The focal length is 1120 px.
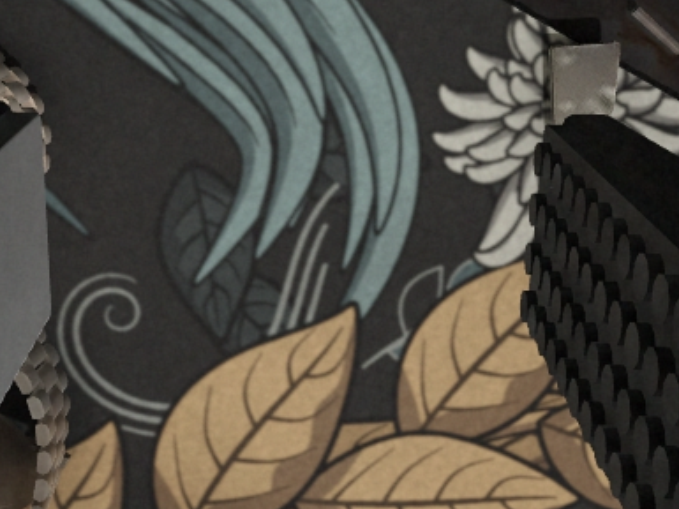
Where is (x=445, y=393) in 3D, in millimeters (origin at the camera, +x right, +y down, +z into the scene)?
(20, 27, 213)

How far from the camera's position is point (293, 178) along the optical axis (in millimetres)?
200

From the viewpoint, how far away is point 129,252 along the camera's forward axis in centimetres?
19.9

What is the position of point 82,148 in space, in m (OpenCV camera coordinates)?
(-0.045, -0.018, 0.194)

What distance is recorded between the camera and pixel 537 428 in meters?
0.217

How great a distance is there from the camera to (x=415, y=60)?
19.8 centimetres

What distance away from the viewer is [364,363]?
210 millimetres

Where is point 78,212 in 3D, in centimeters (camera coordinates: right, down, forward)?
(-4.6, -0.7, 19.7)

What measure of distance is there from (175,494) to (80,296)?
0.139 feet

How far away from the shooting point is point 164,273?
20.1cm

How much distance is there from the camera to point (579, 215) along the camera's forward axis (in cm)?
8.8

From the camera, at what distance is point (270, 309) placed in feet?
0.673

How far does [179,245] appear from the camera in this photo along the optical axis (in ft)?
0.657
